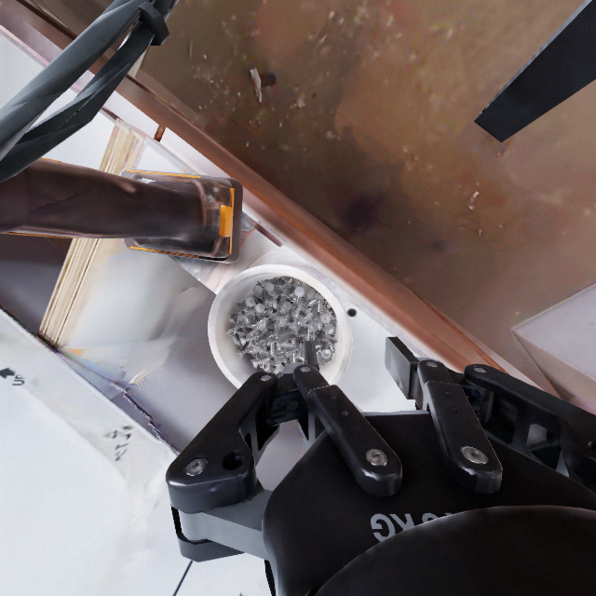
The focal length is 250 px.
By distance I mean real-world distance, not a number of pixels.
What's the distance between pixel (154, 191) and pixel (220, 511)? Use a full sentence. The distance from pixel (154, 191) to pixel (220, 511) is 158 millimetres.
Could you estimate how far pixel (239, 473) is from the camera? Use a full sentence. Pixel (239, 473) is at a depth of 67 millimetres.
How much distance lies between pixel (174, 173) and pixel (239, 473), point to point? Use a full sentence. The distance of pixel (174, 173) from pixel (239, 473) is about 225 millimetres.
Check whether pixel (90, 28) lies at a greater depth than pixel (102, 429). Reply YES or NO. NO
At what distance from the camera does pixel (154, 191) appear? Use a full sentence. The distance between the camera and pixel (154, 191) comes out to 149 millimetres.
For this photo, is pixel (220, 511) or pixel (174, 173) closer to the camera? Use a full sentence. Checking pixel (220, 511) against pixel (174, 173), the one with less depth is pixel (220, 511).
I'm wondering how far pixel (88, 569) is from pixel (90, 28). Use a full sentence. The vector from pixel (90, 28) to pixel (88, 569) has a length of 321 millimetres.
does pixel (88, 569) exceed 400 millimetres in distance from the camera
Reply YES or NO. NO
